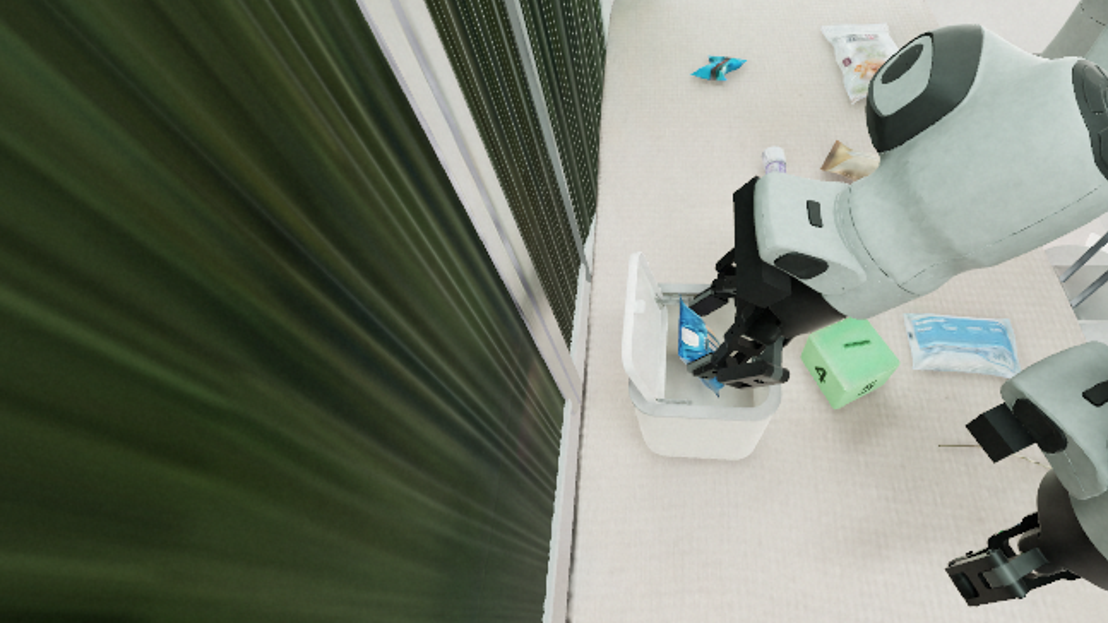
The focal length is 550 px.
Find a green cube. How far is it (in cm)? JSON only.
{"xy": [834, 351], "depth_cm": 62.7}
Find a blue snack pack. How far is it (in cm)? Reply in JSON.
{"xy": [701, 336], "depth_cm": 50.8}
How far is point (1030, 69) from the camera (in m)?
0.300
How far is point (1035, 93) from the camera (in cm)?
28.0
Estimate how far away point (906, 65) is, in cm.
36.5
